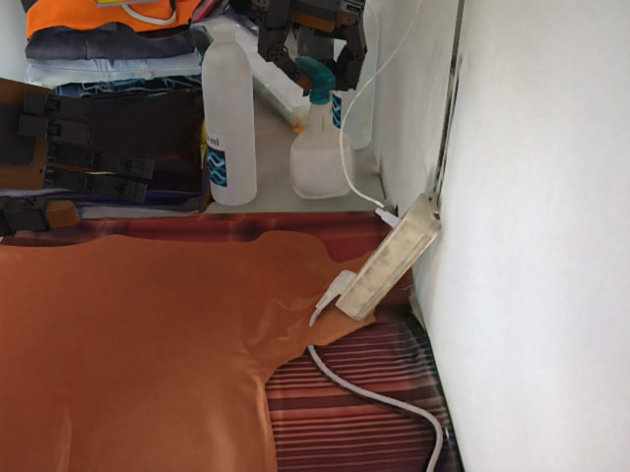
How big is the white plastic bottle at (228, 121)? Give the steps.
Real span ≈ 26.3 cm
Edge pixels: (225, 42), (233, 205)
Span in pixels = √((233 − 225)² + (205 − 42)²) = 163 px
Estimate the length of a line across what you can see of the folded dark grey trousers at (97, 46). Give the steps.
Real span ≈ 29.0 cm
Edge pixels: (26, 46), (195, 46)
Span in pixels = 195 − 26 = 169 px
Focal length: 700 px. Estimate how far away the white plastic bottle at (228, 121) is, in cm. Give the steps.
Depth = focal length × real span / span in pixels = 700 × 26.3 / 163 = 112.9 cm
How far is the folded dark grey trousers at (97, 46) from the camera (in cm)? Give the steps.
Depth = focal length × real span / span in pixels = 700 × 29.0 / 169 = 120.1 cm
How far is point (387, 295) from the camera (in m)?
0.957
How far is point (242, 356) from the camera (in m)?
0.860
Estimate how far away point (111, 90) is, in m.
1.279
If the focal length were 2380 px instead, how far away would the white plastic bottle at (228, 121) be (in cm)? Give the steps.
Depth = focal length × real span / span in pixels = 2380 × 26.3 / 163 = 384.0 cm
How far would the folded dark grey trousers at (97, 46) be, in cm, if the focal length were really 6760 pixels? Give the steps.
Depth = focal length × real span / span in pixels = 6760 × 29.0 / 169 = 1160.0 cm
